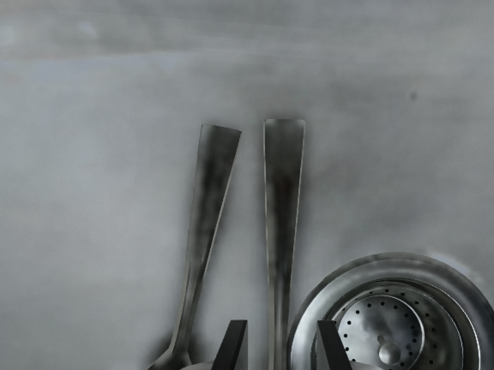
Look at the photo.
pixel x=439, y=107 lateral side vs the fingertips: right
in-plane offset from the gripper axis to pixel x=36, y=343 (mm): 121 left; 13 down
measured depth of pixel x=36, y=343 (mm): 152
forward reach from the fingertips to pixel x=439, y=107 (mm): 26
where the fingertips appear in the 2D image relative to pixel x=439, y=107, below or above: below
